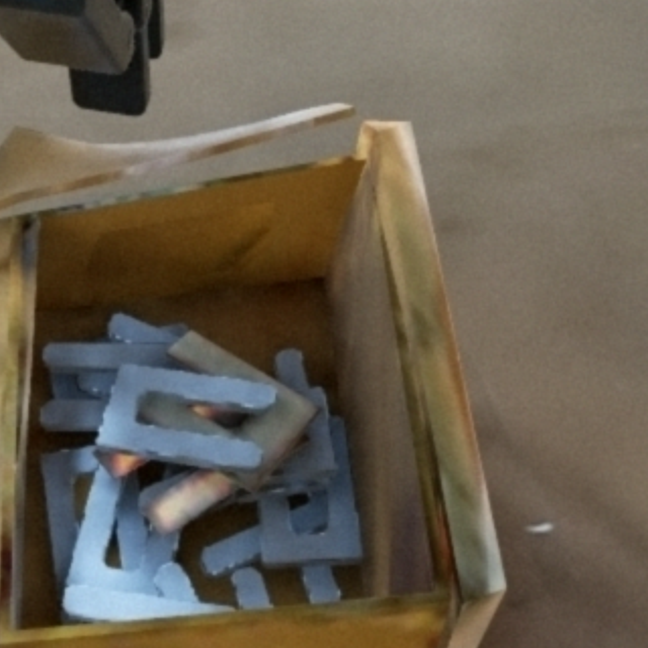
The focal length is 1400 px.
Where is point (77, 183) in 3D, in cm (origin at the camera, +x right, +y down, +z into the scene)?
(-7.3, -4.2, 41.1)

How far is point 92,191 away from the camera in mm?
520

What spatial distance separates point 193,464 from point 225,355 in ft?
0.14

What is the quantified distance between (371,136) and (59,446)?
5.55 inches

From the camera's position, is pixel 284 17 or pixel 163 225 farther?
pixel 284 17

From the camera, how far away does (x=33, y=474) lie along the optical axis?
44.4 cm

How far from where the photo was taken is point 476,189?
21.01 inches

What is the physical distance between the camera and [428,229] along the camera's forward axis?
0.42m

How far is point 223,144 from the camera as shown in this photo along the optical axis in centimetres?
41.9

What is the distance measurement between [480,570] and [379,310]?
89 mm

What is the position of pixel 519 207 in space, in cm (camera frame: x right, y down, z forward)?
(7.2, -4.4, 53.0)

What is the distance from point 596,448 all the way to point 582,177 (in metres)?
0.12

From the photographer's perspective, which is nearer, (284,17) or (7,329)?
(7,329)

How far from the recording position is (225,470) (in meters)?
0.41

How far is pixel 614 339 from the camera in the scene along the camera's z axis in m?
0.50

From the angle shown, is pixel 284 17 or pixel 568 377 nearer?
pixel 568 377

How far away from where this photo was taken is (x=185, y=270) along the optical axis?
18.63 inches
